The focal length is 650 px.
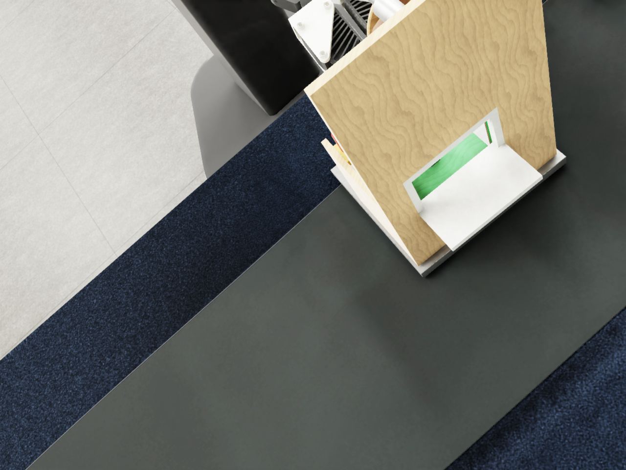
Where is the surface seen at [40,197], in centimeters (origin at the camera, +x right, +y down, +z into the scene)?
(-82.6, -11.4, 198.4)

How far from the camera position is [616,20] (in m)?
0.687

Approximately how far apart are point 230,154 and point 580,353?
0.984 m

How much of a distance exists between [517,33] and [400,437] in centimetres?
35.9

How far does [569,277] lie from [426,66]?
10.73 inches

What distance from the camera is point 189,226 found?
0.790 meters

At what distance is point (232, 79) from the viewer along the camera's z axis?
151.1cm

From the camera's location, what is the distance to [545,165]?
2.085ft

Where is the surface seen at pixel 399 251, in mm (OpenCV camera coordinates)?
(89, 17, 672)

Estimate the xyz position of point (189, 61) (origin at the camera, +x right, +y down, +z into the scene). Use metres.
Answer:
(-0.375, -0.526, 1.984)

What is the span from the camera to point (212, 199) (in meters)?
0.794

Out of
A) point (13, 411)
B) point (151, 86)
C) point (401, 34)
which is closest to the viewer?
point (401, 34)

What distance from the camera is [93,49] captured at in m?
2.182

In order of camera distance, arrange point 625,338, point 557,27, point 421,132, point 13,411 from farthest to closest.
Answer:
1. point 13,411
2. point 557,27
3. point 625,338
4. point 421,132

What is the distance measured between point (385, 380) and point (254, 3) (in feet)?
2.707

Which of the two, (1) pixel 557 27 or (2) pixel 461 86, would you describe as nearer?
(2) pixel 461 86

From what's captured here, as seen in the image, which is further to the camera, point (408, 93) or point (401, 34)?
point (408, 93)

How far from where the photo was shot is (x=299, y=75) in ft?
4.541

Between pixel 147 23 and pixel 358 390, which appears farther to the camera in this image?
pixel 147 23

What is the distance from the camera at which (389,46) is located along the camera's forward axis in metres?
0.405

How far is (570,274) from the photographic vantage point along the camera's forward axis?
0.599 m

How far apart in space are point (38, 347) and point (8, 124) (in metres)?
1.628

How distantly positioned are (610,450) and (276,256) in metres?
0.374
